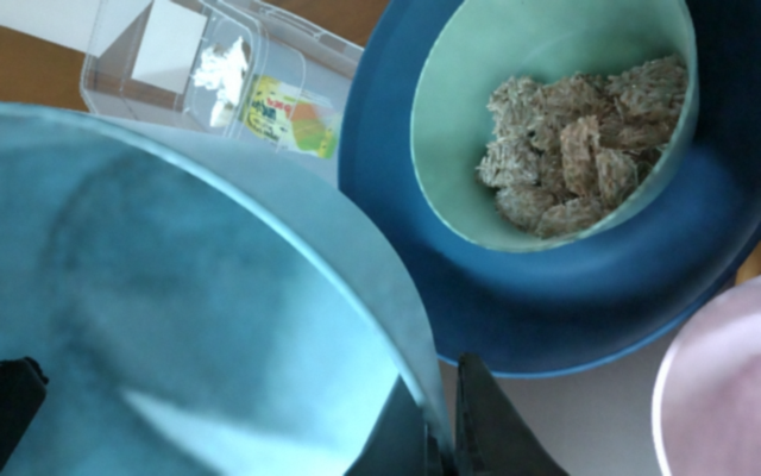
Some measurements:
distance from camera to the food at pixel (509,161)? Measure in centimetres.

24.5 cm.

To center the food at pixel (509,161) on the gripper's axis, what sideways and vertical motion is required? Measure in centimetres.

Right by 4.2 cm, down by 1.4 cm.

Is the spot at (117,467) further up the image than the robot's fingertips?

No.

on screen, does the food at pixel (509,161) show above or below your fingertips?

Above.

